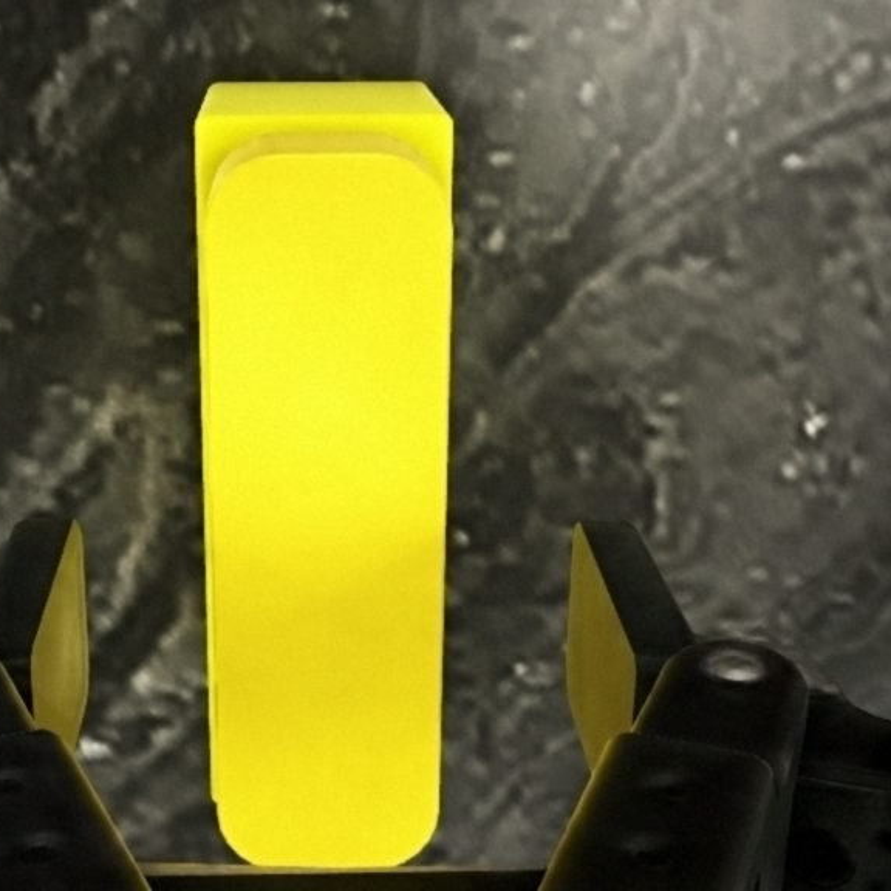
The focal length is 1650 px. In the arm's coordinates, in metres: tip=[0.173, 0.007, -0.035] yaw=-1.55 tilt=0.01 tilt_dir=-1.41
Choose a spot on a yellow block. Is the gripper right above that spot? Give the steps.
Yellow block: pixel (344, 597)
Going straight down, the gripper lands at: (324, 560)
Error right in the image ≈ 0.002 m
Error up in the image ≈ -0.005 m
Image right, in the arm's axes = (cos(yaw), sin(yaw)) = (cos(-1.55), sin(-1.55)) = (0.021, -1.000)
Image up, in the arm's axes = (-sin(yaw), cos(yaw)) = (1.000, 0.021)
Move = error right * image right + error up * image up = 0.002 * (0.021, -1.000) + (-0.005) * (1.000, 0.021) = (-0.005, -0.002) m
New position = tip + move = (0.173, 0.007) + (-0.005, -0.002) = (0.168, 0.005) m
Distance to move = sqrt((-0.005)^2 + (-0.002)^2) = 0.005 m
Lined up (within 0.02 m)? 0.005 < 0.02, so yes
